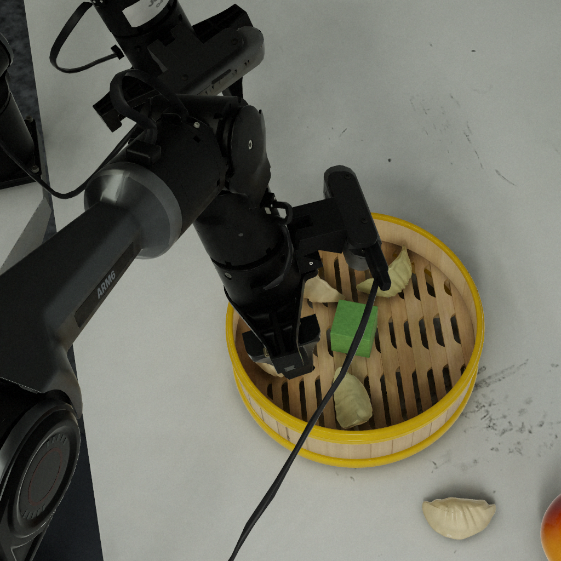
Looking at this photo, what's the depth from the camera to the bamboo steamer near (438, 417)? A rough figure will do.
I'd say 74 centimetres.
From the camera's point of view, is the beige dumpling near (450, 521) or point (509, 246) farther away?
Point (509, 246), I'd say.
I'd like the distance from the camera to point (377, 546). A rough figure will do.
The depth is 75 centimetres.
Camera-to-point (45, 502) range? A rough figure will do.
It's roughly 40 centimetres from the lens.
